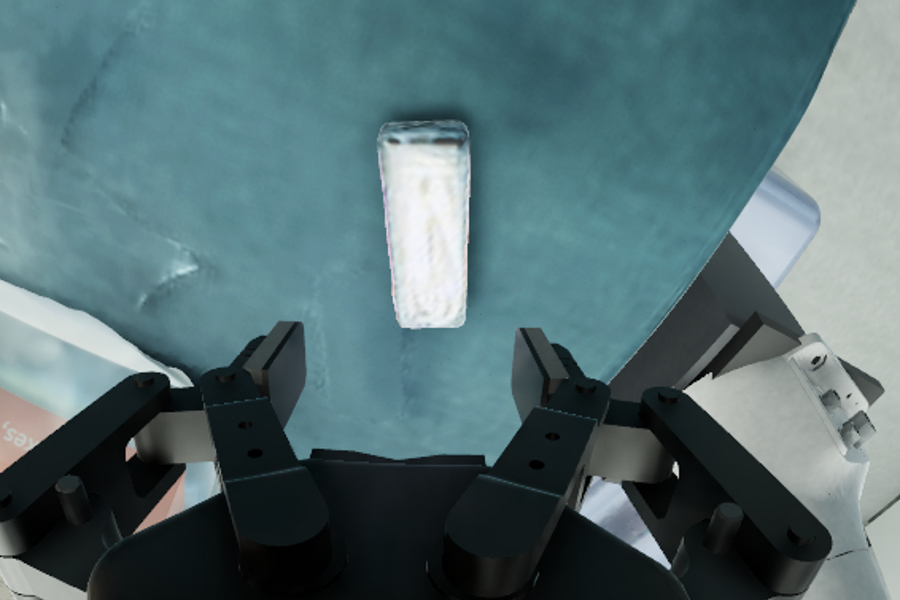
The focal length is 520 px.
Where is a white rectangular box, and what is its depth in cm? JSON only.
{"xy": [430, 212], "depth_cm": 22.0}
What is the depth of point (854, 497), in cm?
19.6
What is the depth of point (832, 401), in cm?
24.0
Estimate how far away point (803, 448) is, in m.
0.214
